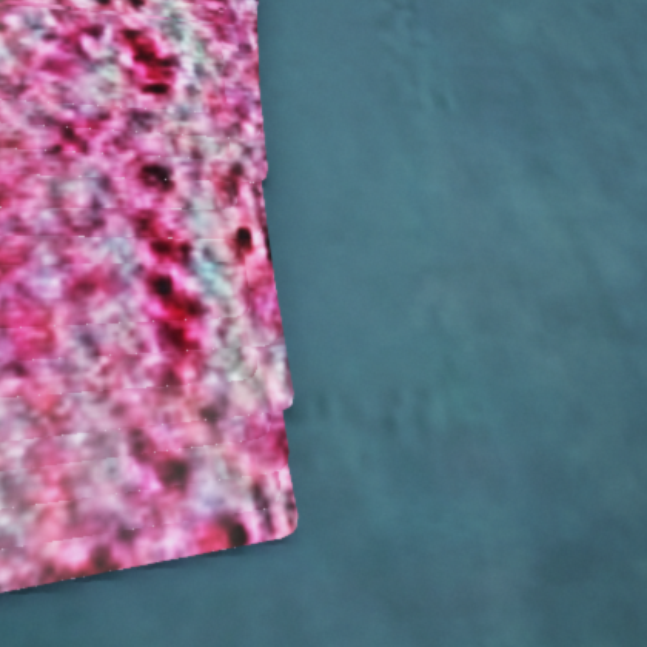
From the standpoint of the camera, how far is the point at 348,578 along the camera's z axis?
0.155m

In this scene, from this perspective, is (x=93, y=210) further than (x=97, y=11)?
No

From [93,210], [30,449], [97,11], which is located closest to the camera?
[30,449]

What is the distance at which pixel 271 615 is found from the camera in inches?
5.91

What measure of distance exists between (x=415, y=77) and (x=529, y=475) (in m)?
0.096

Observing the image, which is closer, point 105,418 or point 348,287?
point 105,418

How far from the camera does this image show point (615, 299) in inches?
7.59

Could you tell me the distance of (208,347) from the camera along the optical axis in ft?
0.546

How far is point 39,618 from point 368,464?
0.057 meters

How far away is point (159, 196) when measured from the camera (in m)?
0.178

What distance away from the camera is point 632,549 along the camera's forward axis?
168 mm

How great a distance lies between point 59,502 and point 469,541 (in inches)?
2.69

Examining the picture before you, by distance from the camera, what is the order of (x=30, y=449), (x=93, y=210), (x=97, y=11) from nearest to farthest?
(x=30, y=449), (x=93, y=210), (x=97, y=11)

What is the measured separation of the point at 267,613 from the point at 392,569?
0.87 inches

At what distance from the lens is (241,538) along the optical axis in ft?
0.502

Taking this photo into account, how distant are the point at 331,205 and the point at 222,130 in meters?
0.027

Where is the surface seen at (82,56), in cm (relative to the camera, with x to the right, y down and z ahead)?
(-4.9, -5.4, 18.9)

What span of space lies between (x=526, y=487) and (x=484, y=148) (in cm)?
7.9

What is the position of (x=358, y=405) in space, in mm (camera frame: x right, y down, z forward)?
(7, 15, 169)

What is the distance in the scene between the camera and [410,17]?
218 mm

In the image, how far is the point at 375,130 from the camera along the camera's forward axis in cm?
20.0

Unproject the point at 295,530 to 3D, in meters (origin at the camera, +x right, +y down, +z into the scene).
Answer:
(-0.004, 0.034, 0.157)
